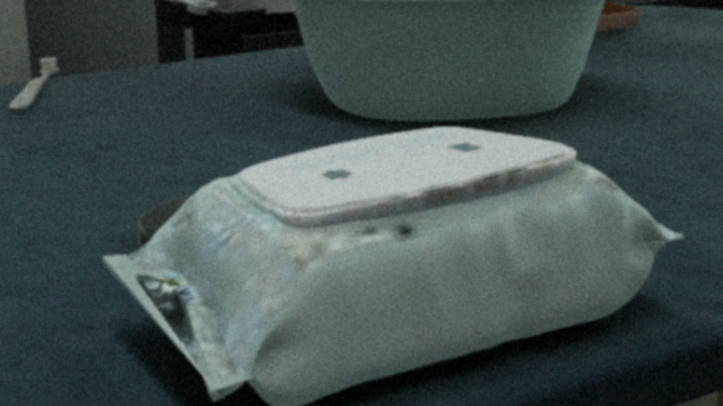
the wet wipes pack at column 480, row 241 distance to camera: 0.37 m.
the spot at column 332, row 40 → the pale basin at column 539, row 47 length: 0.14 m.
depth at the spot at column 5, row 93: 0.90 m.
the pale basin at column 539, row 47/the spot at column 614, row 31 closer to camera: The pale basin at column 539, row 47.
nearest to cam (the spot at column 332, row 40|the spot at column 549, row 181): The spot at column 549, row 181.
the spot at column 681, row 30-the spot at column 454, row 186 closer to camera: The spot at column 454, row 186.
